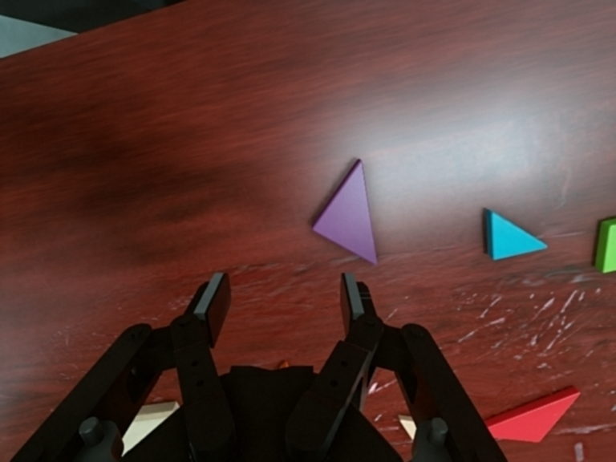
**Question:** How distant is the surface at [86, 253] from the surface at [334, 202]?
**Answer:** 0.221 m

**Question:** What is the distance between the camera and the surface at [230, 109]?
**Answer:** 0.214 m

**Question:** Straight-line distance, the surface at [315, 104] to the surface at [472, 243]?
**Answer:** 0.180 m

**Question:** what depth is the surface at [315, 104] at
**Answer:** 0.214 m

